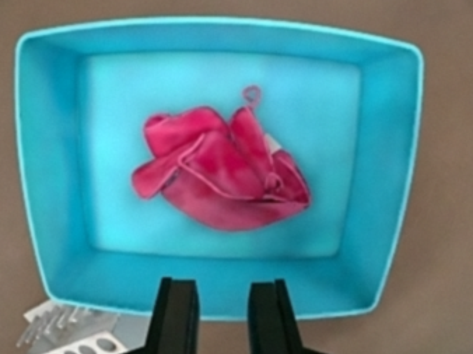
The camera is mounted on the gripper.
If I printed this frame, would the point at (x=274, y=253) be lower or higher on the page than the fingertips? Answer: In the frame, the point at (x=274, y=253) appears higher than the fingertips.
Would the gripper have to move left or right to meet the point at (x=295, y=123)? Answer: Right, as far as I can tell.
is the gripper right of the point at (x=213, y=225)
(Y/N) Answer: Y
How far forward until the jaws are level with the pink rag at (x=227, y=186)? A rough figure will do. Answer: Still 15 centimetres.
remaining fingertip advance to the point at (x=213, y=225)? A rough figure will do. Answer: About 17 centimetres, forward only.
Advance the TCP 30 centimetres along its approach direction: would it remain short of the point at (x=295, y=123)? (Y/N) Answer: N
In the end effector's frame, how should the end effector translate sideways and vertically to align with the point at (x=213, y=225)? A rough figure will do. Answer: You'd move 1 centimetre to the left and 5 centimetres down.
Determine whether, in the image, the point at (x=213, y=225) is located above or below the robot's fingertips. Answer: The point at (x=213, y=225) appears above the robot's fingertips in the image.
